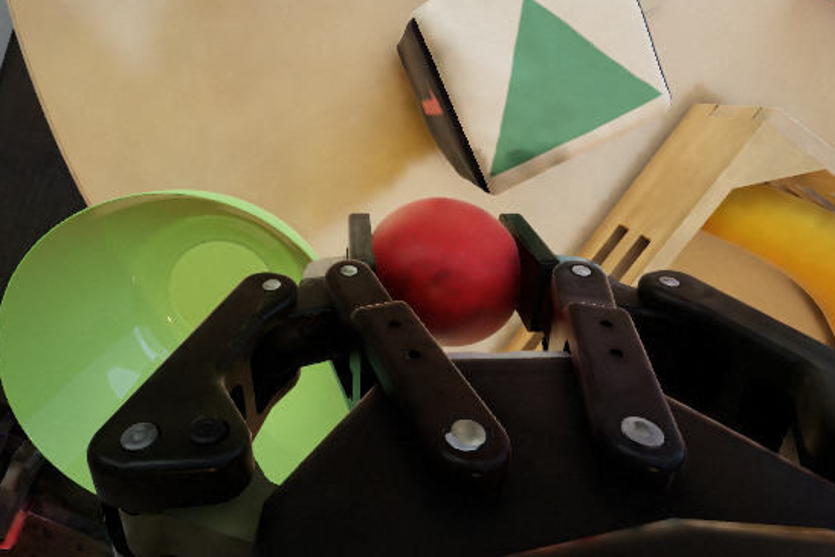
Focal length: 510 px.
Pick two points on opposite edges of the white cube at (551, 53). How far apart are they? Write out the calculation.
Actual size ~ 13.4 cm
Opposite edges: (422, 116), (657, 2)
Size in the image = sqrt((657 - 422)**2 + (116 - 2)**2) = 261 px
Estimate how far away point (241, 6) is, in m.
0.263
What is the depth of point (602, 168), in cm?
28.4
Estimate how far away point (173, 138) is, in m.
0.279
